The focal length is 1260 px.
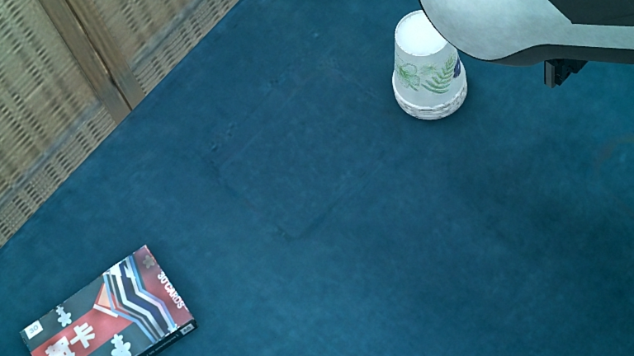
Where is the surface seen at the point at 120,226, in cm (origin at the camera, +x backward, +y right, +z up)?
(-125.1, -19.4, -4.8)

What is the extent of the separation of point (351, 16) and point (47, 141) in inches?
24.28

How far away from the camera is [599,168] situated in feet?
3.943

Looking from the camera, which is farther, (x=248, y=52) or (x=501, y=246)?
(x=248, y=52)

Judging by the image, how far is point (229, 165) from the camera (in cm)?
126.5

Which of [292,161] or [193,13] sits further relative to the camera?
[193,13]

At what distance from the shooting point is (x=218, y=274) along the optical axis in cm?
121.0

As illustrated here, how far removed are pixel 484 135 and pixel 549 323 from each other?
0.204m

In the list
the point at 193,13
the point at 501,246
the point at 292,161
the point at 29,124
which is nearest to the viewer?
the point at 501,246

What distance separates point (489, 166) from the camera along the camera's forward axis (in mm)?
1221

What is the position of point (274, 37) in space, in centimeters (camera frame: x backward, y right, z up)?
(-132.9, -4.5, 14.8)

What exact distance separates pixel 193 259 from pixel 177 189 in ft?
0.267

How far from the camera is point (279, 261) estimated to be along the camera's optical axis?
1.207 meters

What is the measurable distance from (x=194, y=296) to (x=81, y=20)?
61.0 cm

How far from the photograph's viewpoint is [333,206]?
122.6 cm

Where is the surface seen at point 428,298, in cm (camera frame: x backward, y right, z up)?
(-116.7, 10.3, -11.2)

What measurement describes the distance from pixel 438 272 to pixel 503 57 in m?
0.492

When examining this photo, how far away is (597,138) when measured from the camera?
121.7cm

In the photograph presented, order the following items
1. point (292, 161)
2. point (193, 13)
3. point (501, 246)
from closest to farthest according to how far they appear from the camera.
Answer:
point (501, 246) → point (292, 161) → point (193, 13)

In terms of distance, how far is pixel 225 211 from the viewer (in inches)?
48.86

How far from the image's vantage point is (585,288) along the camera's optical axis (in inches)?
45.20

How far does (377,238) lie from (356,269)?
0.038 m

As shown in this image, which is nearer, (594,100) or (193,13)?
(594,100)
